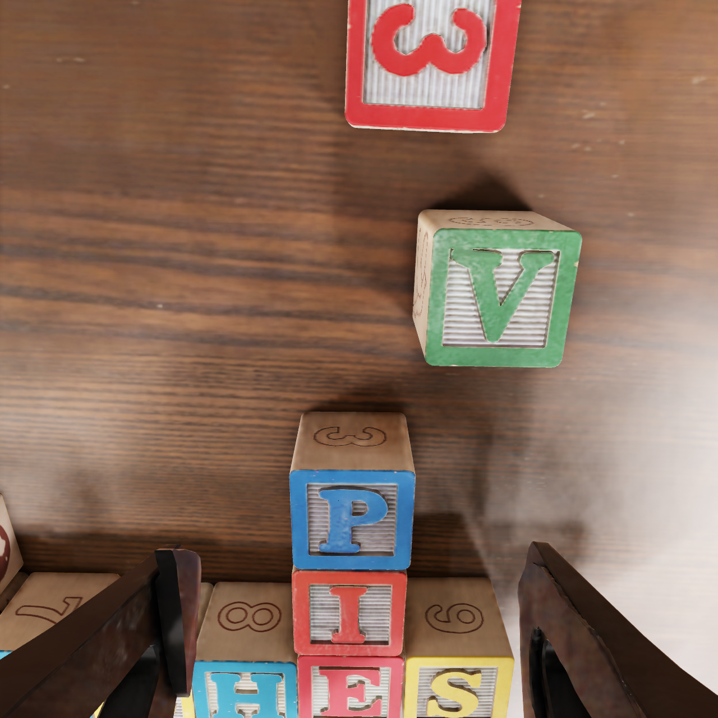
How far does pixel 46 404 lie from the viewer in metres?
0.157

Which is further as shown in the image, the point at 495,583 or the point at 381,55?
the point at 495,583

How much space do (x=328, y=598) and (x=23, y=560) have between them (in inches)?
4.16

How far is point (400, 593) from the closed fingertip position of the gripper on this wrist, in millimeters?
56

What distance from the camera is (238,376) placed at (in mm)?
154

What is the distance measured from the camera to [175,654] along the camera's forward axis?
8.5 centimetres

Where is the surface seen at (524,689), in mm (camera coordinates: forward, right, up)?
(85, 26, -51)

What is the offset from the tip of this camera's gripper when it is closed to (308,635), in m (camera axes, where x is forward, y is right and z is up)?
(0.055, -0.012, -0.038)

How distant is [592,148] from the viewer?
13.2 cm

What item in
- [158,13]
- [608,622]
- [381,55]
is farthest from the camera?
[158,13]

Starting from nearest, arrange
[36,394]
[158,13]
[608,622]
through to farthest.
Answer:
[608,622]
[158,13]
[36,394]

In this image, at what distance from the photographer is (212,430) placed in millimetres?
160

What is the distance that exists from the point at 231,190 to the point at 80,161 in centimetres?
3.6

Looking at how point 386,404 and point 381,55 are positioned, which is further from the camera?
point 386,404

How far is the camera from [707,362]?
15.2 cm

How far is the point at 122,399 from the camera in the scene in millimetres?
157

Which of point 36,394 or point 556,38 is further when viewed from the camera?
point 36,394

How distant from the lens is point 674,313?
0.147 meters

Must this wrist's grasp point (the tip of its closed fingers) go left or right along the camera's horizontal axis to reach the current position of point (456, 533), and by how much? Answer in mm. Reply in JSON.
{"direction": "right", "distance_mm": 32}

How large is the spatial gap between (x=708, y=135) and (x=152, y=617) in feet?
0.502

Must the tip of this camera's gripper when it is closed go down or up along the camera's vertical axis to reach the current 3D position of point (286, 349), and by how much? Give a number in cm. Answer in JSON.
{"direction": "up", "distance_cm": 4.0}

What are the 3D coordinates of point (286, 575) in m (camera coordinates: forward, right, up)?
(0.181, -0.024, -0.071)

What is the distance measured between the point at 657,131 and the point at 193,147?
11.0cm

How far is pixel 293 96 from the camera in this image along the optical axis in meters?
0.127

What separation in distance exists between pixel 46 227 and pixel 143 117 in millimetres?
38

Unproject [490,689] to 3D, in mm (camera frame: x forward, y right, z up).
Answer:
(159, 38, -95)

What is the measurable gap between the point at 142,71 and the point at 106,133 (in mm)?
17
